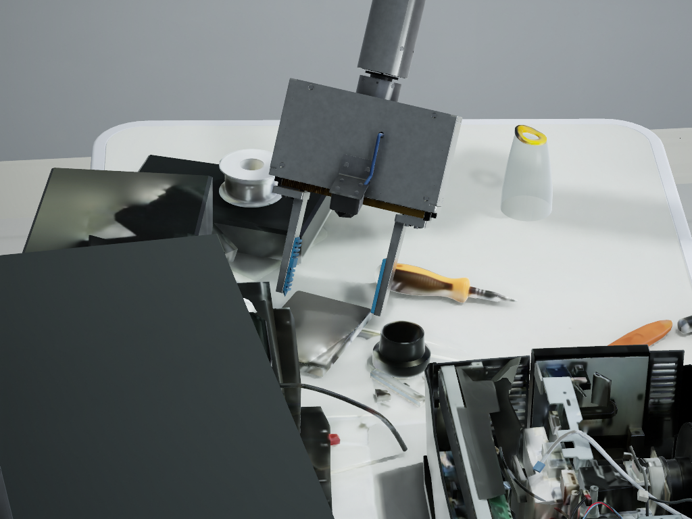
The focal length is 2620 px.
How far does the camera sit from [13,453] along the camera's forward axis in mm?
1409

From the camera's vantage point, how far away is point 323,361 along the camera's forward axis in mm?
2145

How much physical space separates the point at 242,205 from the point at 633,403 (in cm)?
45.4

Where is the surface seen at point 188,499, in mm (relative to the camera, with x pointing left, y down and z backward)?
(83, 126, -1376)

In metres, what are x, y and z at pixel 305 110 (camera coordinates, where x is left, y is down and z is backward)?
(0.033, -0.124, -2.176)

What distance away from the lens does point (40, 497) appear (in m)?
1.375

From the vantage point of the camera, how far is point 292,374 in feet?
6.679

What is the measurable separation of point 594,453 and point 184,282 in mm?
582

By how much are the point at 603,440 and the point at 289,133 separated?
0.373 m

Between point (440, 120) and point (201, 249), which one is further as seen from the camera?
point (440, 120)

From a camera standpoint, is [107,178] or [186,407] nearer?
[186,407]

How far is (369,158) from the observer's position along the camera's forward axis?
217.0cm

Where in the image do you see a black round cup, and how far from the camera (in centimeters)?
(411,358), 214.2 centimeters

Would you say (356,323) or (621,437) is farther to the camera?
(356,323)

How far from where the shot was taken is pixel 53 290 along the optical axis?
1550 millimetres

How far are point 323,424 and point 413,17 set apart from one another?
352 mm

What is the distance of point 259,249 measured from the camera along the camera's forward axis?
2300mm

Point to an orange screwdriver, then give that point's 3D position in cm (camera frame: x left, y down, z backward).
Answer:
(405, 276), at (-5.1, 1.4, -224.3)

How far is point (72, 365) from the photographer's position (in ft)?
4.864
